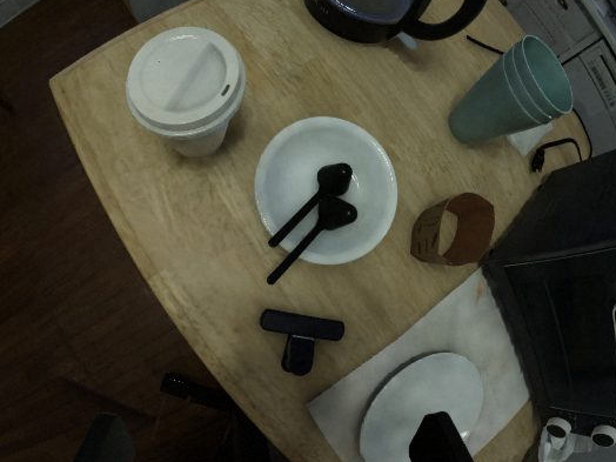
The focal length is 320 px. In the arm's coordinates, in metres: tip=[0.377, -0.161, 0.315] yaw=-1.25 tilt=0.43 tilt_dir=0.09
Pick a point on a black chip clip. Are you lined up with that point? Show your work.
Black chip clip: pixel (278, 322)
Going straight down, the gripper lands at: (242, 305)
Offset right in the image ≈ 0.033 m
Offset up in the image ≈ -0.015 m
Image right, in the arm's axes = (cos(yaw), sin(yaw)) = (cos(-1.25), sin(-1.25)) = (0.315, -0.949)
Image up, in the arm's axes = (-sin(yaw), cos(yaw)) = (0.949, 0.315)
Move = offset right × image right + offset up × image up = 0.033 × (0.315, -0.949) + (-0.015) × (0.949, 0.315) = (-0.004, -0.036) m
Goal = tip + move = (0.377, -0.161) + (-0.004, -0.036) = (0.373, -0.197) m
Length of the move = √((-0.004)² + (-0.036)²) = 0.036 m
Lined up (within 0.02 m)? 0.036 ≥ 0.02, so no
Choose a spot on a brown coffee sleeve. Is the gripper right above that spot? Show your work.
Brown coffee sleeve: pixel (482, 214)
Going straight down, the gripper lands at: (242, 305)
Offset right in the image ≈ 0.260 m
Offset up in the image ≈ 0.083 m
Image right, in the arm's axes = (cos(yaw), sin(yaw)) = (cos(-1.25), sin(-1.25)) = (0.315, -0.949)
Image up, in the arm's axes = (-sin(yaw), cos(yaw)) = (0.949, 0.315)
Move = offset right × image right + offset up × image up = 0.260 × (0.315, -0.949) + 0.083 × (0.949, 0.315) = (0.161, -0.221) m
Goal = tip + move = (0.377, -0.161) + (0.161, -0.221) = (0.538, -0.382) m
Length of the move = √(0.161² + (-0.221)²) = 0.273 m
Lined up (within 0.02 m)? 0.273 ≥ 0.02, so no
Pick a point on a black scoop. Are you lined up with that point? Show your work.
Black scoop: pixel (335, 211)
Going straight down, the gripper lands at: (242, 305)
Offset right in the image ≈ 0.082 m
Offset up in the image ≈ 0.088 m
Image right, in the arm's axes = (cos(yaw), sin(yaw)) = (cos(-1.25), sin(-1.25)) = (0.315, -0.949)
Image up, in the arm's axes = (-sin(yaw), cos(yaw)) = (0.949, 0.315)
Move = offset right × image right + offset up × image up = 0.082 × (0.315, -0.949) + 0.088 × (0.949, 0.315) = (0.109, -0.050) m
Goal = tip + move = (0.377, -0.161) + (0.109, -0.050) = (0.486, -0.211) m
Length of the move = √(0.109² + (-0.050)²) = 0.120 m
Lined up (within 0.02 m)? 0.120 ≥ 0.02, so no
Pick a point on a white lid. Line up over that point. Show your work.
White lid: pixel (201, 68)
Going straight down, the gripper lands at: (242, 305)
Offset right in the image ≈ -0.036 m
Offset up in the image ≈ 0.178 m
Image right, in the arm's axes = (cos(yaw), sin(yaw)) = (cos(-1.25), sin(-1.25)) = (0.315, -0.949)
Image up, in the arm's axes = (-sin(yaw), cos(yaw)) = (0.949, 0.315)
Move = offset right × image right + offset up × image up = -0.036 × (0.315, -0.949) + 0.178 × (0.949, 0.315) = (0.158, 0.090) m
Goal = tip + move = (0.377, -0.161) + (0.158, 0.090) = (0.535, -0.071) m
Length of the move = √(0.158² + 0.090²) = 0.182 m
Lined up to begin with (within 0.02 m)? 0.182 ≥ 0.02, so no
